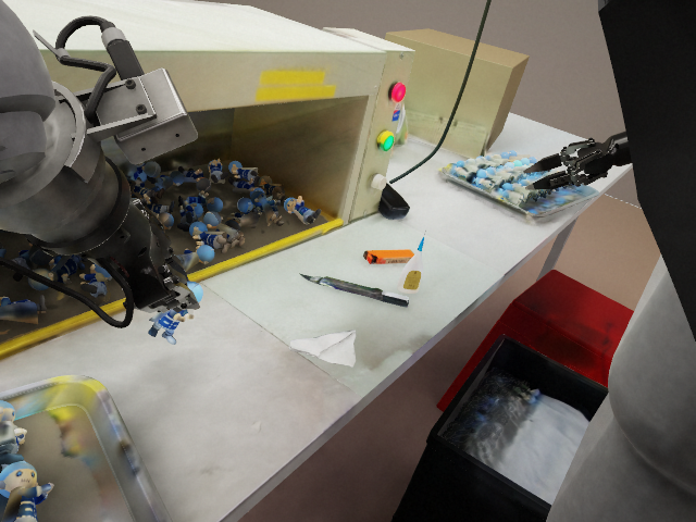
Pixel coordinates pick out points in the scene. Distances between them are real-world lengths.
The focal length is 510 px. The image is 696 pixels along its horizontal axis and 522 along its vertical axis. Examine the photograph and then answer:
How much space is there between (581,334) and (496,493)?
0.644m

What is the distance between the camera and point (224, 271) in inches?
26.31

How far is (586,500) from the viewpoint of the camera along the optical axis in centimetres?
33.0

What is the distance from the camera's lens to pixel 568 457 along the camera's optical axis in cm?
101.0

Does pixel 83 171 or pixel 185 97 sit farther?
pixel 185 97

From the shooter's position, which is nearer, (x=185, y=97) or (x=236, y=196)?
(x=185, y=97)

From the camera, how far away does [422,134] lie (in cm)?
136.7

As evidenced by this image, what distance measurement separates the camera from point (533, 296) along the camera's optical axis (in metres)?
1.451

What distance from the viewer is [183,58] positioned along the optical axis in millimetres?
484

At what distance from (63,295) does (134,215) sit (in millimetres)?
274

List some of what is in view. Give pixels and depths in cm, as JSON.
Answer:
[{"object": "figurine", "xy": [160, 321], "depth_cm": 48.9}]

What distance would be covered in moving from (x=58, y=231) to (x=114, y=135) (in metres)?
0.067

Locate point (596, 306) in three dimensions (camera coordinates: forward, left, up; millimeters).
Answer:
(1459, -706, -128)

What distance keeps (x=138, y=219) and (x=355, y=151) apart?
19.15 inches

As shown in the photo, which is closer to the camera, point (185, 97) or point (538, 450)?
point (185, 97)

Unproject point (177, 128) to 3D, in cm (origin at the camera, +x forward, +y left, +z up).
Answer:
(28.4, 9.4, 7.3)

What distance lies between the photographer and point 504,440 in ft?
3.310

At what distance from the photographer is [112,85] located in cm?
28.2
